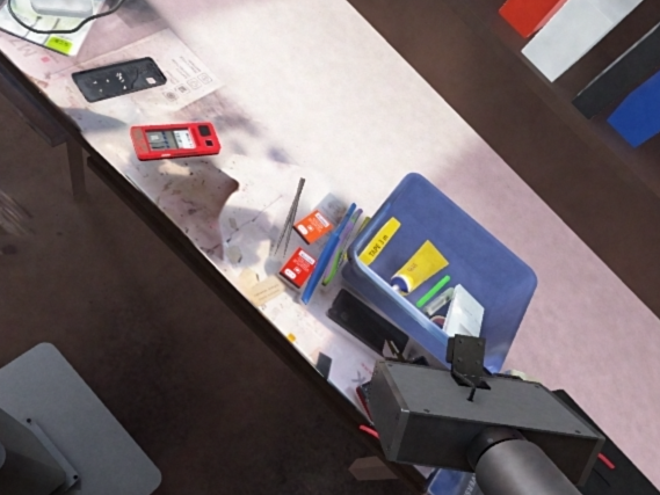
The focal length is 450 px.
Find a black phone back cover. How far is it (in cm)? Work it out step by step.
Position in the image: (135, 70)
Edges: (78, 88), (160, 70)
Apparent size = √((160 − 78)² + (88 − 70)²) = 84 px
Actual size ≈ 12.0 cm
Distance = focal length × actual size ÷ apparent size = 450 × 12.0 ÷ 84 = 64.3 cm
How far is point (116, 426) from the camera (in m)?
1.156
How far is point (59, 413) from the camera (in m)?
1.125
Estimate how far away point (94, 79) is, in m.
0.602
